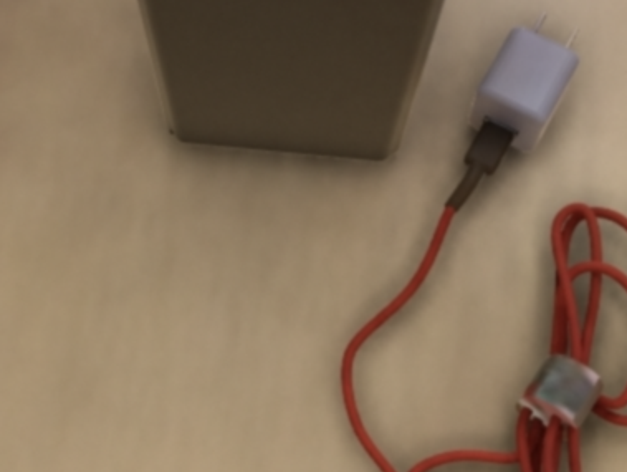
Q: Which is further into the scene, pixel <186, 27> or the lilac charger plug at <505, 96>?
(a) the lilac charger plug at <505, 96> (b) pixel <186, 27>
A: (a) the lilac charger plug at <505, 96>
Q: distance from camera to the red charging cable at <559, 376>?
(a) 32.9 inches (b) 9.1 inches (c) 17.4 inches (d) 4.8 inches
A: (c) 17.4 inches
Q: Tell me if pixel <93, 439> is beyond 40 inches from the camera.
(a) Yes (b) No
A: (b) No
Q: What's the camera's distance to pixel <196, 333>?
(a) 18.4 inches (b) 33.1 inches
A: (a) 18.4 inches
